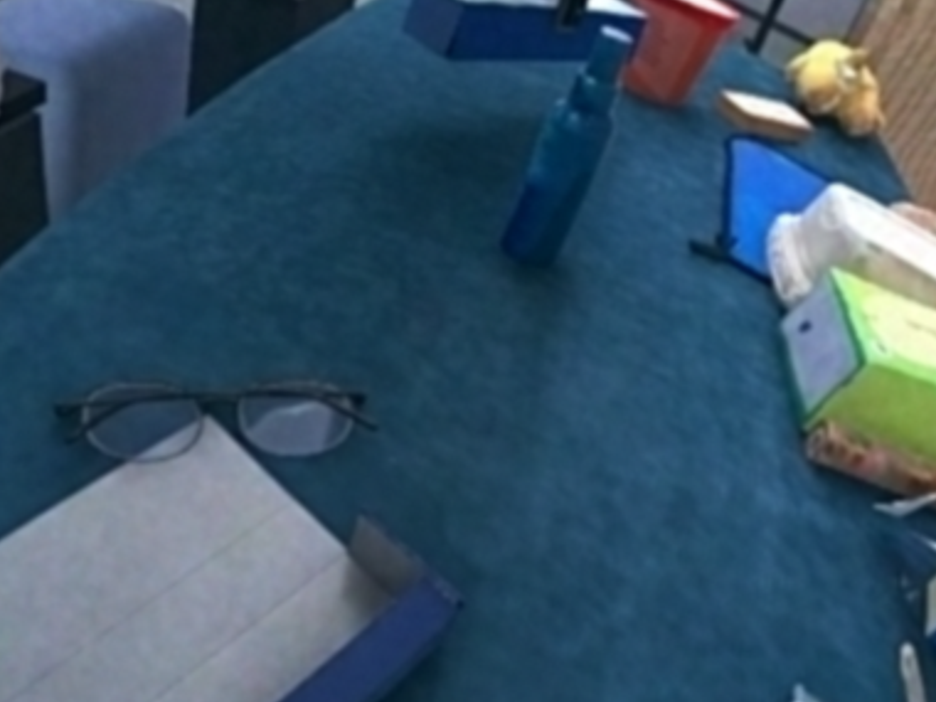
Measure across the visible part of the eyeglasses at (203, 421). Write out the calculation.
Real size ≈ 12.4 cm
Opposite edges: (81, 421), (374, 421)
Size in the image = 374 − 81 = 293 px
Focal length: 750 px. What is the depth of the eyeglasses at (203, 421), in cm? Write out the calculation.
Depth = focal length × real size / size in the image = 750 × 12.4 / 293 = 31.7 cm
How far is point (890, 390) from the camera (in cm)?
36.7
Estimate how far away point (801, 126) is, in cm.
75.8
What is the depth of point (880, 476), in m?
0.384
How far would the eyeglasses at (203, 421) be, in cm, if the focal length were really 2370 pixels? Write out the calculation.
Depth = focal length × real size / size in the image = 2370 × 12.4 / 293 = 100.3 cm
